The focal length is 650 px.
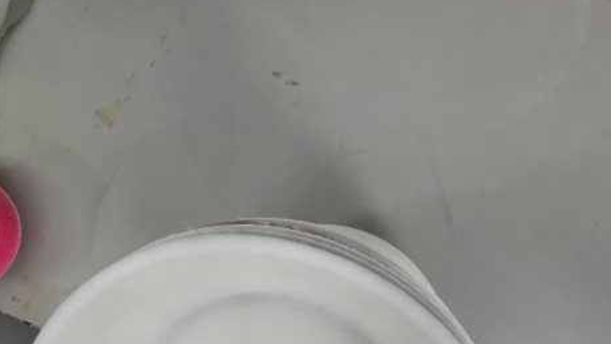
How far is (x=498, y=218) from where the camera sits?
0.570 m

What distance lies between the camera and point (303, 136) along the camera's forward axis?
0.587m

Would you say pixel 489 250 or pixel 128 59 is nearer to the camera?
pixel 489 250

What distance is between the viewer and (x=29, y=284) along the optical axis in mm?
596

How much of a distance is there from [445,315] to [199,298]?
9.2 centimetres

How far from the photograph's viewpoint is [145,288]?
22.7cm

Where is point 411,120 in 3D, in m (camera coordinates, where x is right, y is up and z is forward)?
(0.087, 0.044, 0.581)

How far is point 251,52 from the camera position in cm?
59.6

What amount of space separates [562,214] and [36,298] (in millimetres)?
472

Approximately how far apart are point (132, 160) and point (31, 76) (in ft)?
0.441

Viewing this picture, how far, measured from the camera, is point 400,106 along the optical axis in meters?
0.583

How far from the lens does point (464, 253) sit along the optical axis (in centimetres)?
57.0

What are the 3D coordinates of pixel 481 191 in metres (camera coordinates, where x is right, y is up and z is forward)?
(0.143, -0.017, 0.572)

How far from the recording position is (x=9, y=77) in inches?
24.15

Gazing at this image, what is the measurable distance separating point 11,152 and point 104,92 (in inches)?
4.38
